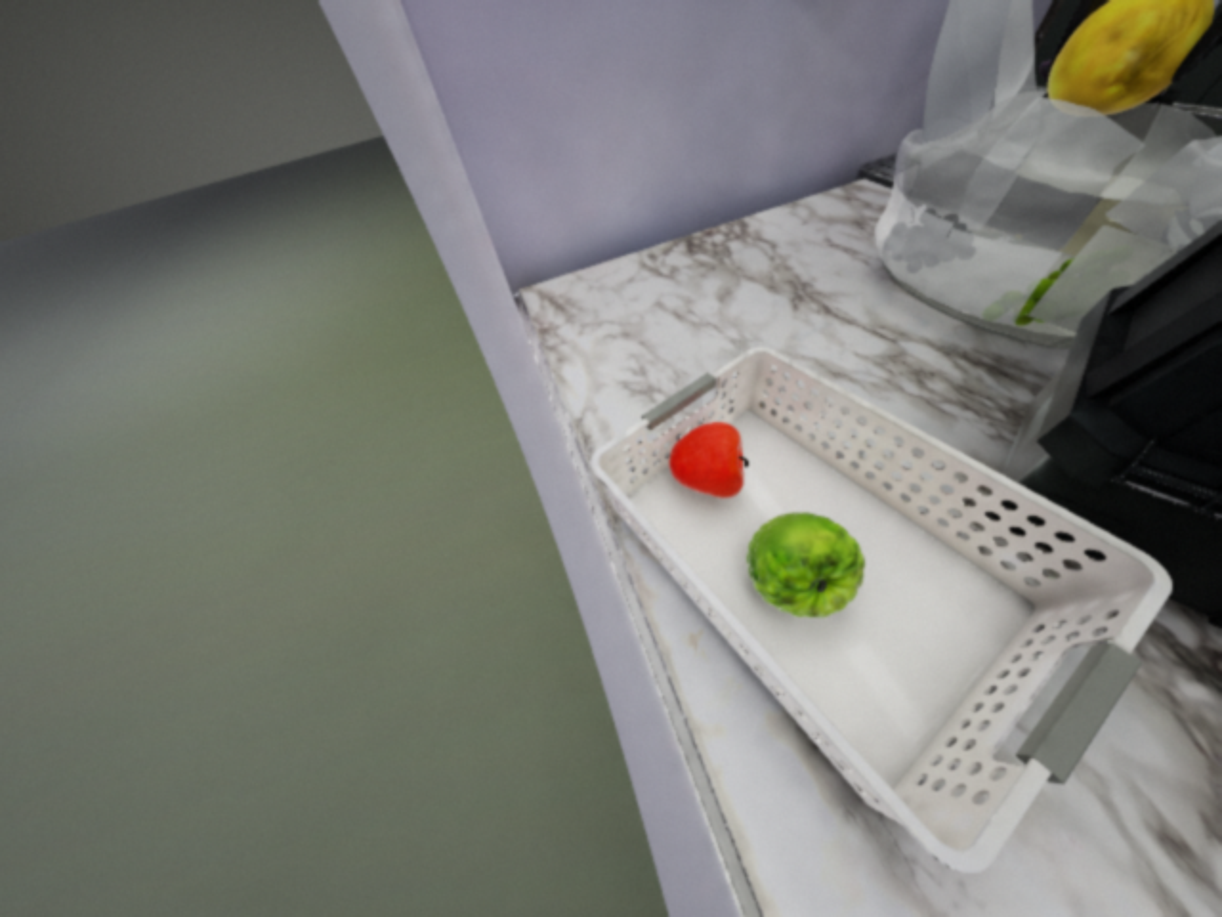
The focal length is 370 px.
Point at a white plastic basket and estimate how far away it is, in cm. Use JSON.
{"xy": [839, 681], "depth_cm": 25.8}
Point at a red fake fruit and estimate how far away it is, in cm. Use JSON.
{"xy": [701, 457], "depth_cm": 31.1}
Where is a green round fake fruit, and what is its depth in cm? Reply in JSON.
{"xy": [802, 556], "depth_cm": 24.3}
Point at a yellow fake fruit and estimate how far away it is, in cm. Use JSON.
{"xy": [1135, 44], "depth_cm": 25.7}
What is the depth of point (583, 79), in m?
0.51
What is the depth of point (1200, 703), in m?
0.23
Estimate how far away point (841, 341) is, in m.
0.46
